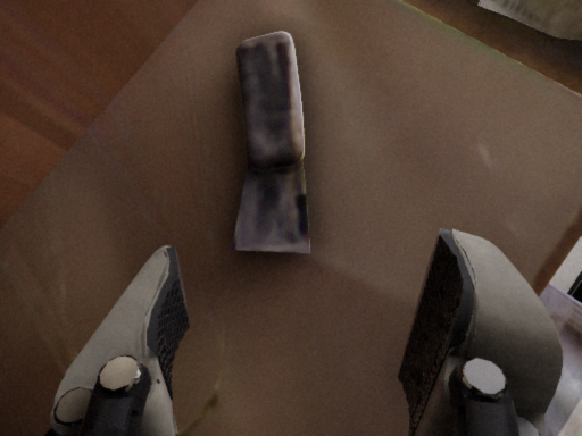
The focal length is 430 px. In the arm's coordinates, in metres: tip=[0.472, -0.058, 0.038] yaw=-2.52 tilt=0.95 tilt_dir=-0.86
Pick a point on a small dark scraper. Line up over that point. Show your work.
Small dark scraper: pixel (264, 102)
Where the gripper would land: (314, 271)
Error right in the image ≈ -0.022 m
Error up in the image ≈ 0.066 m
Image right, in the arm's axes = (cos(yaw), sin(yaw)) = (cos(-2.52), sin(-2.52)) = (-0.813, -0.582)
Image up, in the arm's axes = (-sin(yaw), cos(yaw)) = (0.582, -0.813)
Move = error right * image right + error up * image up = -0.022 * (-0.813, -0.582) + 0.066 * (0.582, -0.813) = (0.056, -0.041) m
Target = tip + move = (0.472, -0.058) + (0.056, -0.041) = (0.528, -0.099) m
Distance to move = sqrt(0.056^2 + (-0.041)^2) = 0.069 m
Lined up before the move (within 0.02 m)? 0.069 >= 0.02, so no
